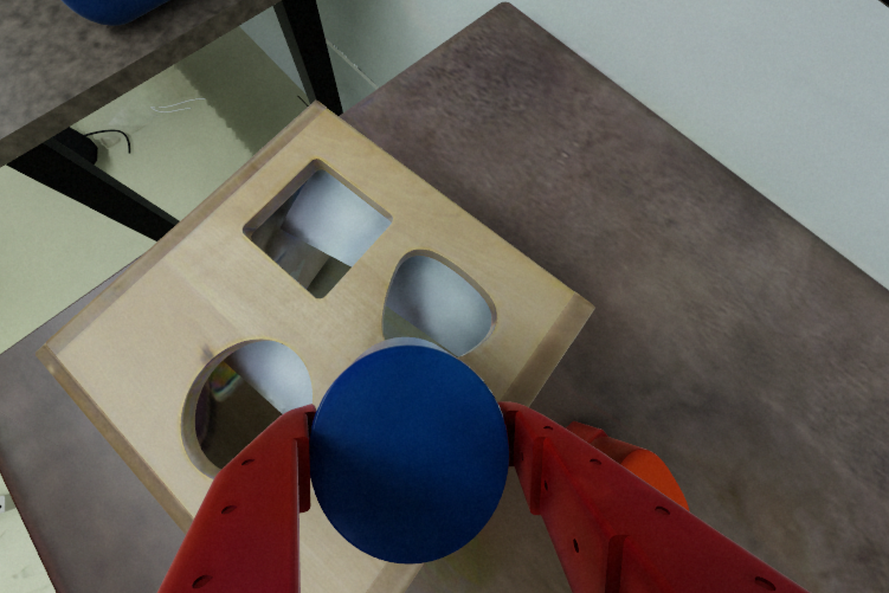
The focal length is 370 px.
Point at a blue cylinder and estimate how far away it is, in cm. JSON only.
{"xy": [379, 462], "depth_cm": 6.6}
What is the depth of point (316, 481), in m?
0.065
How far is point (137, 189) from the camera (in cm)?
111.2
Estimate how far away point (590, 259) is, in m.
0.280
